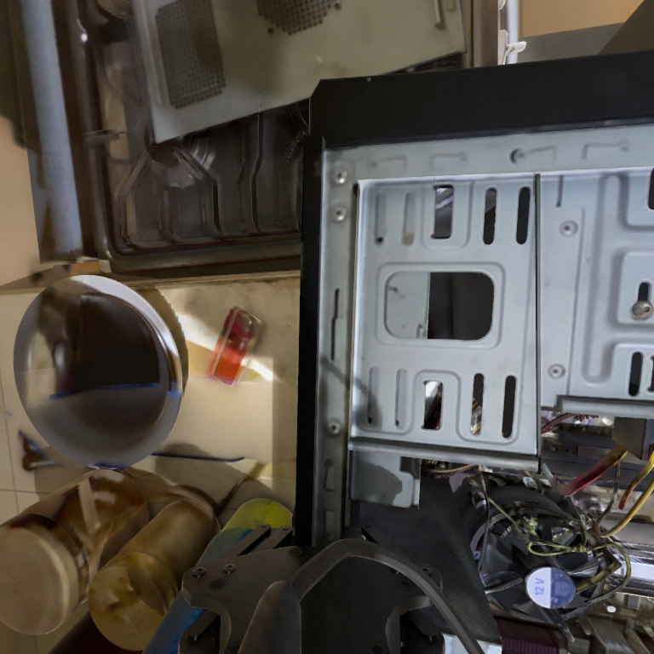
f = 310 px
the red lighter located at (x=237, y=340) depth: 12.7 in.
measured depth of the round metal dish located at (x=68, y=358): 14.5 in.
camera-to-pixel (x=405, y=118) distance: 4.6 in.
